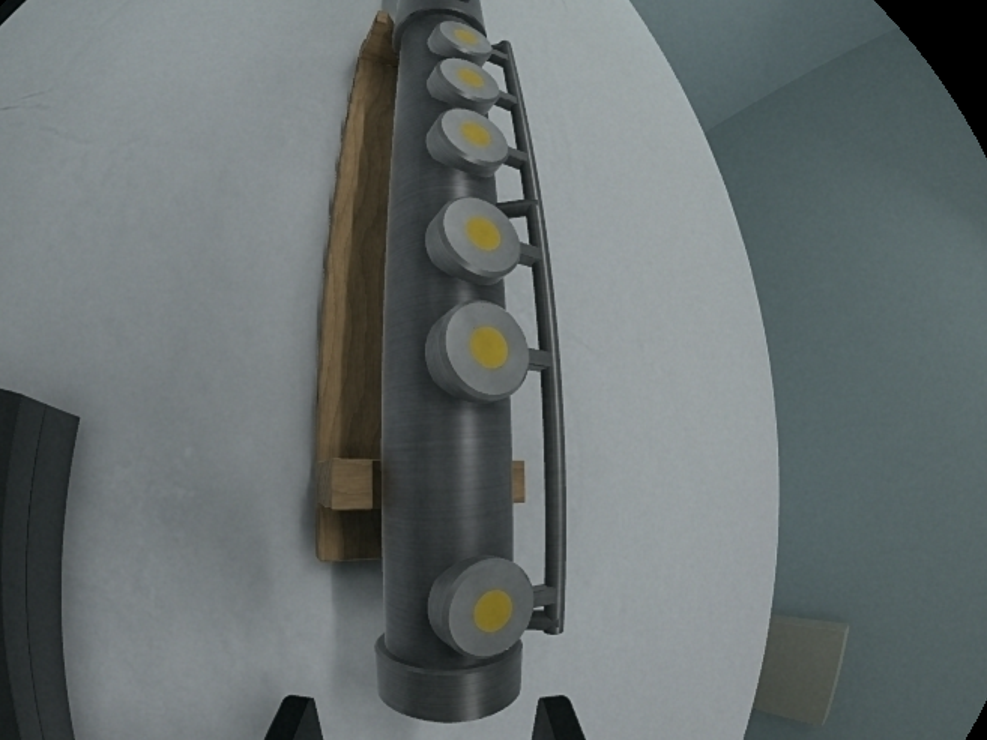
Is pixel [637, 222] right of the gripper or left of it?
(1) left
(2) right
(2) right

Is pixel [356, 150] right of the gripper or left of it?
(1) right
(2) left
(2) left

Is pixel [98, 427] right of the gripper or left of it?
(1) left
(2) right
(1) left

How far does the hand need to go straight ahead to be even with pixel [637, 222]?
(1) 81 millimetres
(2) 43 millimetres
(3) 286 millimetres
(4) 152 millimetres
(4) 152 millimetres

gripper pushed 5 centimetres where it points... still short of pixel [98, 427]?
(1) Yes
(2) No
(2) No

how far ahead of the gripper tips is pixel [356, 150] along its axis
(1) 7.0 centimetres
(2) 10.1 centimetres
(1) 7.0 centimetres

